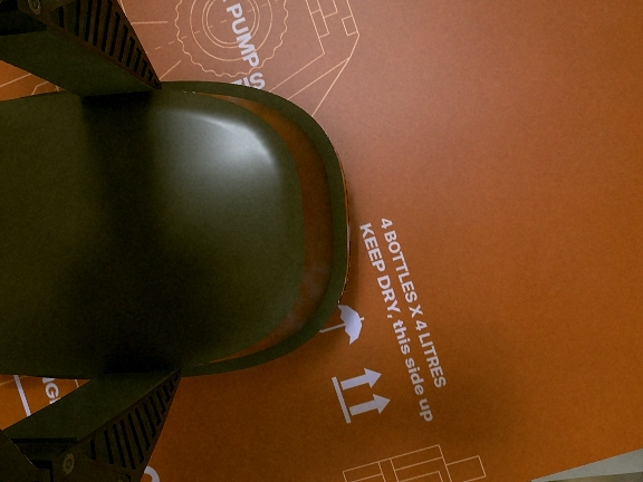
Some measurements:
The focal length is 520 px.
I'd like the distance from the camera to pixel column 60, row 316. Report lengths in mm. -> Maybe 182 mm.
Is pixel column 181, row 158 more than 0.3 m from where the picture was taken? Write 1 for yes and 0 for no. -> 0
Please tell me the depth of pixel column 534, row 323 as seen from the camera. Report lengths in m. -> Maybe 0.239 m.
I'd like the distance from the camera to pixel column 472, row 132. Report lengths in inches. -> 9.4 in or so.
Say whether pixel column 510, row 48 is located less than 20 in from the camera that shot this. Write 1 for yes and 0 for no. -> 1
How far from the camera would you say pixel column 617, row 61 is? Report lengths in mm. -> Close to 232 mm.
